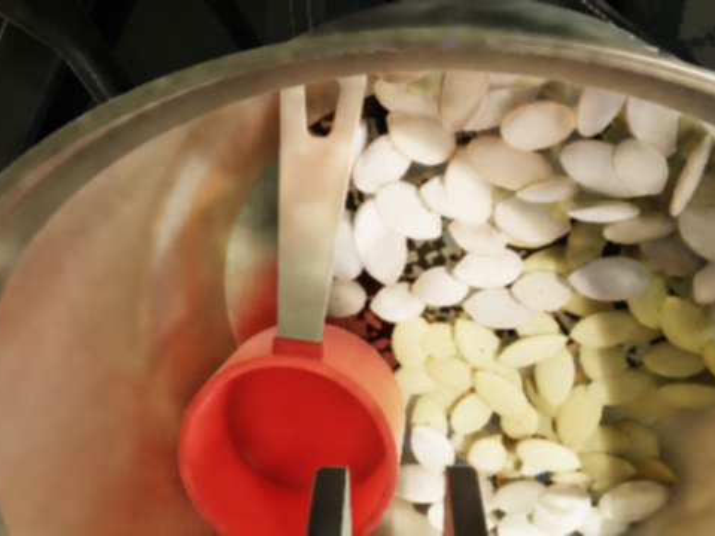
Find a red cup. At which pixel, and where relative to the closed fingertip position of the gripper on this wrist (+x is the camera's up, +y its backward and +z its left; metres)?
(252, 487), offset (-0.011, -0.050, 0.036)

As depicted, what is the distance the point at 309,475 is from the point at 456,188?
0.303 feet

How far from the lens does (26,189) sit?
101mm

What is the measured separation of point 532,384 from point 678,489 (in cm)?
4.9

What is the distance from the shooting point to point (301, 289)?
0.568 ft

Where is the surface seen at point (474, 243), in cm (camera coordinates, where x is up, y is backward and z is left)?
(0.6, -17.7, -2.7)

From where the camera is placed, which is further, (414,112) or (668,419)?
(668,419)

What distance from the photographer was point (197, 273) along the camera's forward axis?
0.650ft

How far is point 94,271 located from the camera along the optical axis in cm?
16.1

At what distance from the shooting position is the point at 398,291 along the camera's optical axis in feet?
0.62

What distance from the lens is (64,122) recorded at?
25.3 cm

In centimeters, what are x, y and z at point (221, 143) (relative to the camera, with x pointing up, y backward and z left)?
(2.8, -17.6, 3.1)

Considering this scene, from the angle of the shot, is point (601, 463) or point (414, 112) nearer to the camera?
point (414, 112)

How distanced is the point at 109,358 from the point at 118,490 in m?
0.03

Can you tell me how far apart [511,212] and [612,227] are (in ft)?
0.07

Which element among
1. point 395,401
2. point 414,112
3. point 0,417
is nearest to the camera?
point 0,417

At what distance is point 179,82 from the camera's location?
8.5cm

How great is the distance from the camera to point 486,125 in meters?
0.16
